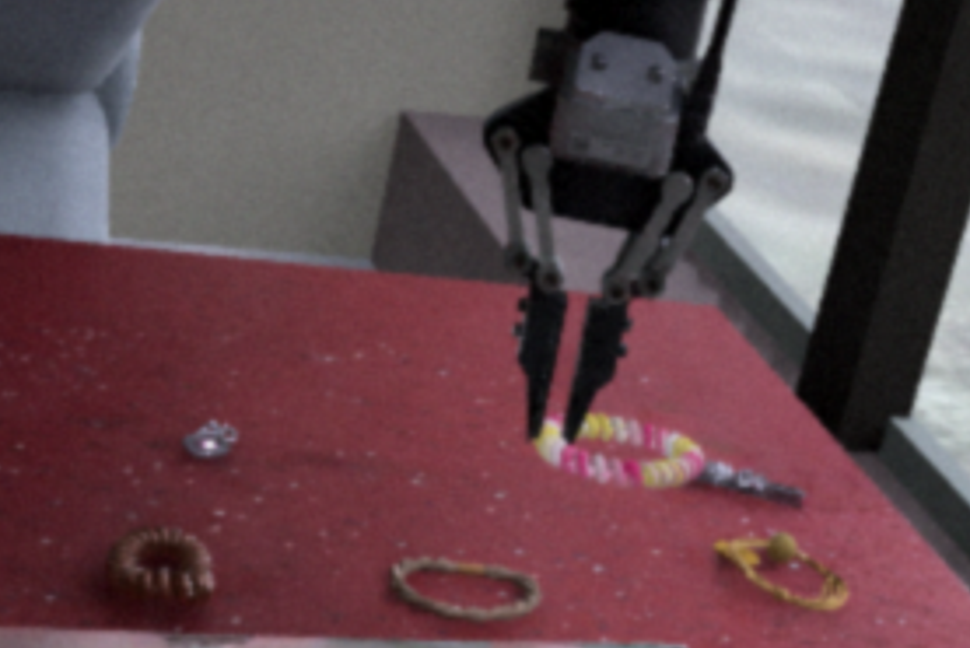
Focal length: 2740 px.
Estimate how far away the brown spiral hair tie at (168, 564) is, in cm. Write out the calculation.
Physical size ~ 4.0 cm
Endpoints: (105, 557), (209, 569)
Size in the image = sqrt((209 - 105)**2 + (569 - 557)**2) = 105 px
Depth = focal length * physical size / size in the image = 2740 * 4.0 / 105 = 104.4 cm
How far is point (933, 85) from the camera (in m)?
2.32
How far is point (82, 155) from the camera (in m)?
1.70
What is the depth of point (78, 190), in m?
1.69
